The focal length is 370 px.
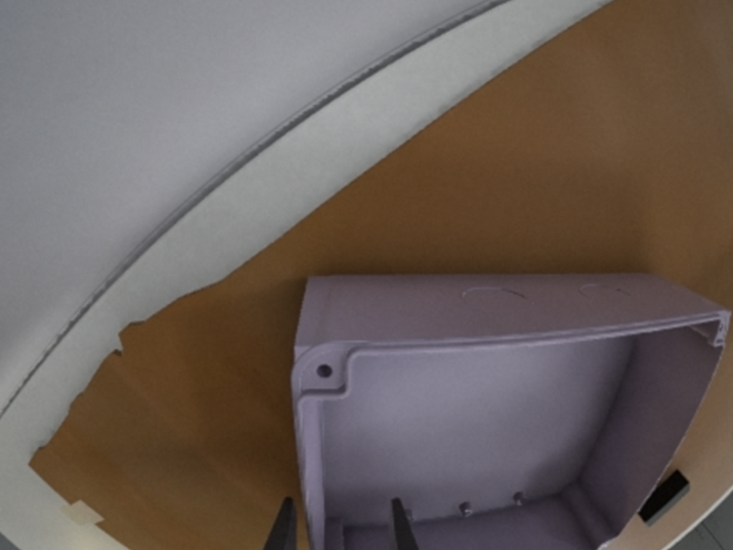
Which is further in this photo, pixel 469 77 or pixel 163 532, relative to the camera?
pixel 163 532

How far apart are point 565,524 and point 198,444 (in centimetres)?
19.8

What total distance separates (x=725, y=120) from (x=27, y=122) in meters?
0.25

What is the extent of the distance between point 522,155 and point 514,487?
6.54 inches

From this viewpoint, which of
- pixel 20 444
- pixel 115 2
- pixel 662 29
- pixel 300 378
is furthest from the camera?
pixel 20 444

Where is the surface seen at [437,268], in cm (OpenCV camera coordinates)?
(2.5, -0.2, 12.4)

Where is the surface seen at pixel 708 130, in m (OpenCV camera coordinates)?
(0.174, -0.071, 0.116)

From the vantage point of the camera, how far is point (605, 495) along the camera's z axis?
0.14 m

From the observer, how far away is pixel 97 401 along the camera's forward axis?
13.1 cm

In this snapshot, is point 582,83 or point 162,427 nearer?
point 582,83

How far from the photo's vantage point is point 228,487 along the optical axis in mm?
151

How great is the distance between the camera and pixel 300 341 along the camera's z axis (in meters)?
0.07

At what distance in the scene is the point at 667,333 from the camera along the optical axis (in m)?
0.12

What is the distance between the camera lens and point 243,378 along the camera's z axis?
0.431 feet

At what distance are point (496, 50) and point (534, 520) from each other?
0.742 feet

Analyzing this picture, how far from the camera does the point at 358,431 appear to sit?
14.0cm

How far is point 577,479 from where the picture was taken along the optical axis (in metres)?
0.17
